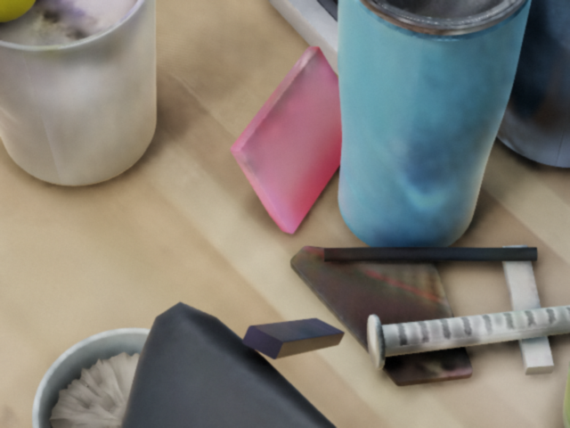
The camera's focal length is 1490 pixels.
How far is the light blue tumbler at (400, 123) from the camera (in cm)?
69.8
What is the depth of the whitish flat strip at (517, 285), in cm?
74.5
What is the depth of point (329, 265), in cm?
74.2
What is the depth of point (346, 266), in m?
0.742
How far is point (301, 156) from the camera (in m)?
0.756
